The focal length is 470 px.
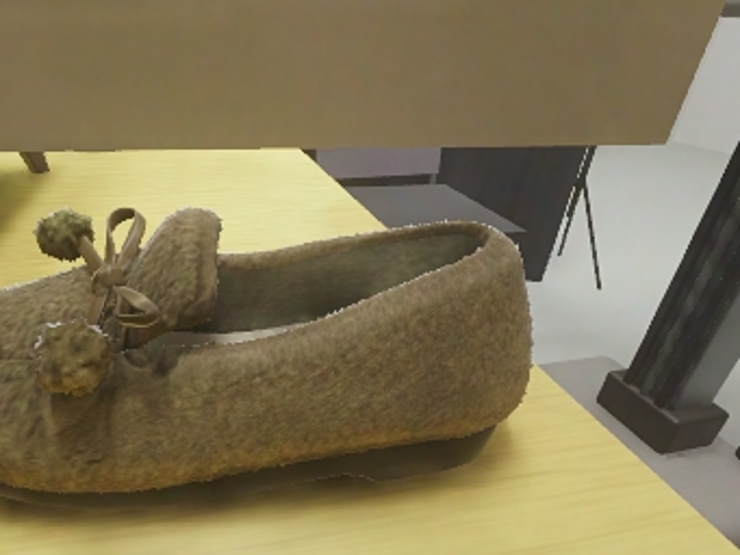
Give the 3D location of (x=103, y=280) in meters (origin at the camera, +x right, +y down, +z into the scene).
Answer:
(-0.093, 0.001, 0.143)

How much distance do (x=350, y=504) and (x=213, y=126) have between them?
143 mm

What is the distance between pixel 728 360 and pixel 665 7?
1077 mm

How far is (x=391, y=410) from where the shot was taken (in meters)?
0.157

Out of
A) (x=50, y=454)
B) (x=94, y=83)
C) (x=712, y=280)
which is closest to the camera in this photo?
(x=94, y=83)

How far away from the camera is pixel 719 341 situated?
95.2cm

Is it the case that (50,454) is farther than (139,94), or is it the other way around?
(50,454)

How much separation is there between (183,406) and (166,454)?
1.7 centimetres

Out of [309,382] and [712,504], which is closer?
[309,382]

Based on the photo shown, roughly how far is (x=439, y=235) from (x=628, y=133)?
0.091 m

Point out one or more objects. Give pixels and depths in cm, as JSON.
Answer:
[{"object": "brown fuzzy shoe", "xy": [320, 376], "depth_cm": 14.6}]

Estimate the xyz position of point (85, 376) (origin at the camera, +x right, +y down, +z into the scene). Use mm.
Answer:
(-82, 28, 117)

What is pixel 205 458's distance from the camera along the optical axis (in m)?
0.141

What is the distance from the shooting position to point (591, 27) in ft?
0.302

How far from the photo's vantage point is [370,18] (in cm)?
7.7

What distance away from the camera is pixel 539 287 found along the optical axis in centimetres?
208.0

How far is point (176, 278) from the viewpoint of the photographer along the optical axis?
0.137m

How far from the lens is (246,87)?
2.94 inches
